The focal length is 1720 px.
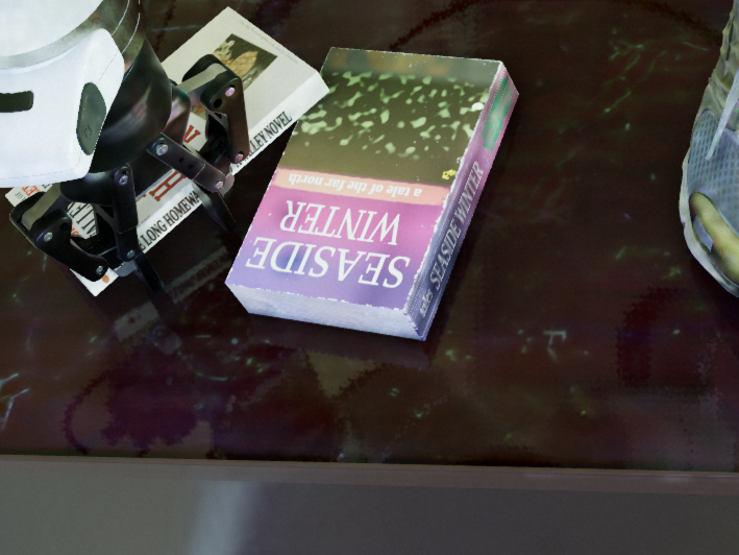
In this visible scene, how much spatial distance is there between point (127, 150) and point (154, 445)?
0.165m

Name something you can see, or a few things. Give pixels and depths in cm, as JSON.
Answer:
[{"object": "thick book", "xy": [404, 181], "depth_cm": 93.4}]

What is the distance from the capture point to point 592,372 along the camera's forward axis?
2.850 feet

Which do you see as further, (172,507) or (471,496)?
(172,507)

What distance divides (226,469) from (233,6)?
1.104ft

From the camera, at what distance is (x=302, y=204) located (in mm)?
942

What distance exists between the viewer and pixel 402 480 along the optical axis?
0.874 metres

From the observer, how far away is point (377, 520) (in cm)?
92.2

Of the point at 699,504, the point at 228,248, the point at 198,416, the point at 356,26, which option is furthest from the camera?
the point at 356,26

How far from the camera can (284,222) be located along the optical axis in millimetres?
938

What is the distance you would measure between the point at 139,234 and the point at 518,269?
211mm

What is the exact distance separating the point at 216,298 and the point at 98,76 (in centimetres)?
20.8

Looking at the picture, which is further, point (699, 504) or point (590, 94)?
point (590, 94)

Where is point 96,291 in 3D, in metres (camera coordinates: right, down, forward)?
(-0.153, 0.008, 0.958)

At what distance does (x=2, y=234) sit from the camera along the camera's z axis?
1.027m

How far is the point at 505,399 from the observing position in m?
0.872

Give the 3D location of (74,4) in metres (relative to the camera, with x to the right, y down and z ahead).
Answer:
(-0.131, -0.121, 0.759)

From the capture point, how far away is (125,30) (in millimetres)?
794
